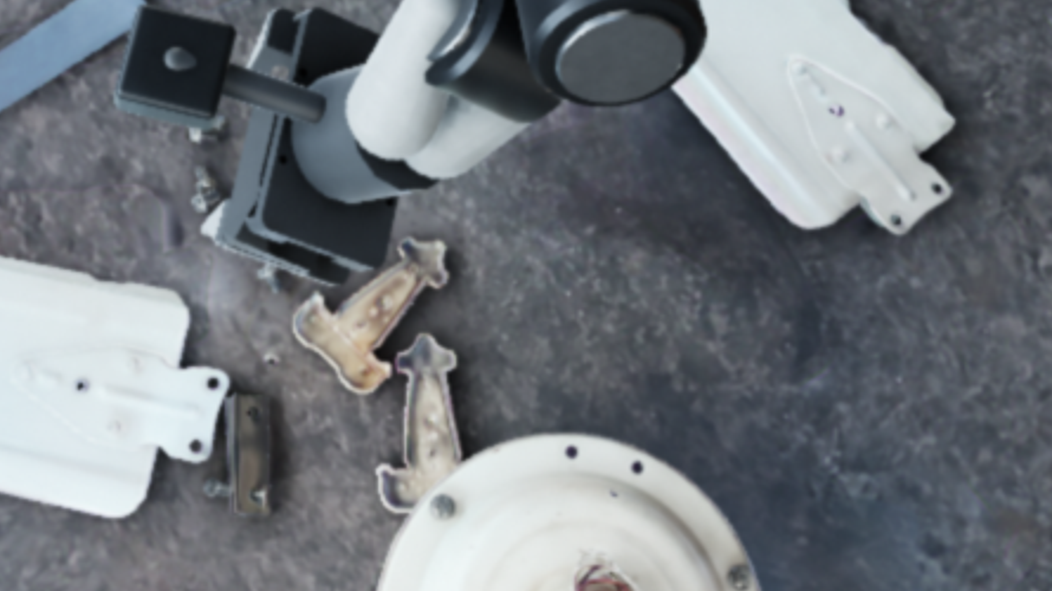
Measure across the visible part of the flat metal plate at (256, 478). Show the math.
Actual size ≈ 6.2 cm
Edge pixels: (236, 394), (236, 517)
Size in pixels = 517 - 394 = 123 px
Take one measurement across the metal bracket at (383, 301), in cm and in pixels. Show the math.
Actual size ≈ 8.9 cm
Edge pixels: (326, 359), (441, 243)
Size in pixels = √((441 - 326)² + (359 - 243)²) = 163 px
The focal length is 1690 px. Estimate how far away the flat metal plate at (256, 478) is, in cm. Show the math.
Distance = focal length × actual size / size in pixels = 1690 × 6.2 / 123 = 85.2 cm
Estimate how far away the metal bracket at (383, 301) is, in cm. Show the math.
Distance = focal length × actual size / size in pixels = 1690 × 8.9 / 163 = 92.3 cm
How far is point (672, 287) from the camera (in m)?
0.922
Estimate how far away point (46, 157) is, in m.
0.918
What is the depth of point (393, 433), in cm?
88.6
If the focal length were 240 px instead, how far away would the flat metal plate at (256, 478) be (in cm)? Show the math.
Distance = focal length × actual size / size in pixels = 240 × 6.2 / 123 = 12.1 cm
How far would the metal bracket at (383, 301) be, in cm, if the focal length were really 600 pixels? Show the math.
Distance = focal length × actual size / size in pixels = 600 × 8.9 / 163 = 32.8 cm
